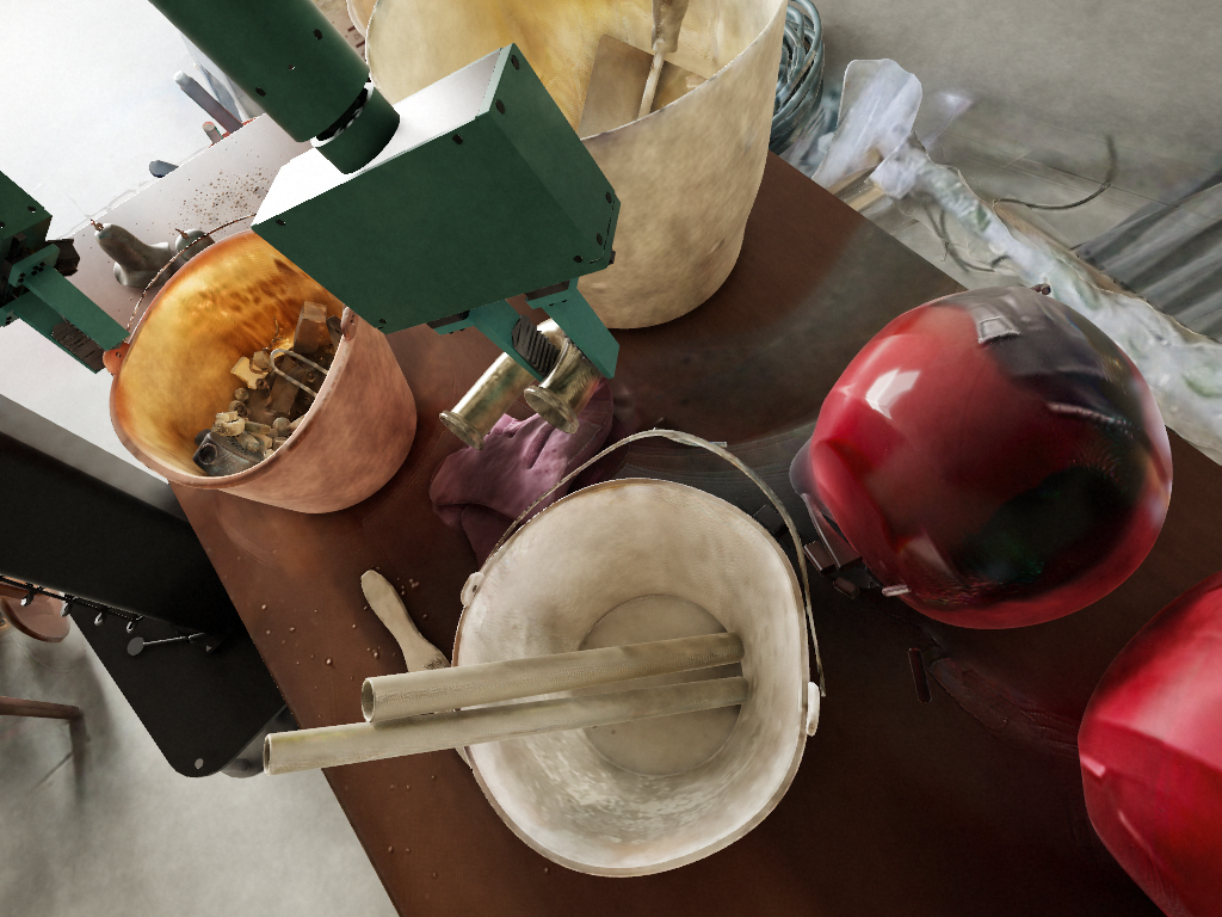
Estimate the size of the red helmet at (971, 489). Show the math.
Actual size ≈ 21.4 cm
Endpoints: (883, 594), (1105, 334)
Size in pixels = √((1105 - 883)² + (594 - 334)²) = 342 px
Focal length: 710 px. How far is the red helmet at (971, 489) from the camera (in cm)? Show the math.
Depth = focal length × actual size / size in pixels = 710 × 21.4 / 342 = 44.4 cm
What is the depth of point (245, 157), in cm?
99.4
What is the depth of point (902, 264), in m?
0.763
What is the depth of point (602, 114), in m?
0.791
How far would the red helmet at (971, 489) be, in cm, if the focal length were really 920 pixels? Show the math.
Depth = focal length × actual size / size in pixels = 920 × 21.4 / 342 = 57.6 cm
